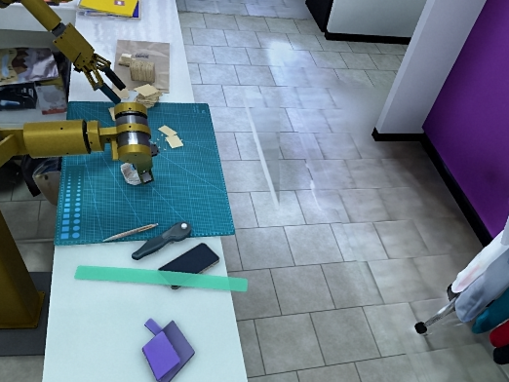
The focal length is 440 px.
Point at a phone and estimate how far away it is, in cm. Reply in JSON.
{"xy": [200, 261], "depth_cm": 111.3}
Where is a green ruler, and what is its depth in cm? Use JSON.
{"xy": [160, 280], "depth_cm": 105.7}
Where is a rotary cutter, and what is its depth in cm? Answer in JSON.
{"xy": [178, 232], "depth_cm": 114.4}
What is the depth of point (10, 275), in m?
1.74
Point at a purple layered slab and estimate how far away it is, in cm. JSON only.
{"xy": [162, 350], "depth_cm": 93.7}
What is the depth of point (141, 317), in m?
1.00
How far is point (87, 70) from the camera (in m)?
1.30
